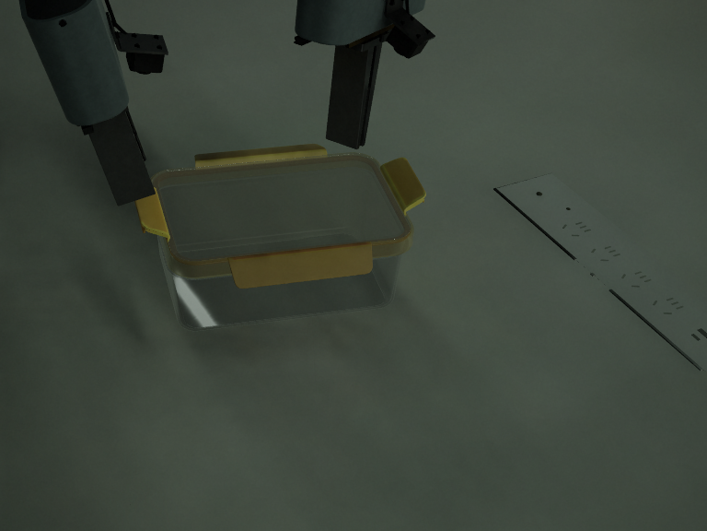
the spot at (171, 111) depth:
133 cm
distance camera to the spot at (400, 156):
129 cm
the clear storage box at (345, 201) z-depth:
108 cm
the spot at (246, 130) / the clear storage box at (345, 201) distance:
27 cm
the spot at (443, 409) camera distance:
100 cm
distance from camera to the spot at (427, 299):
111 cm
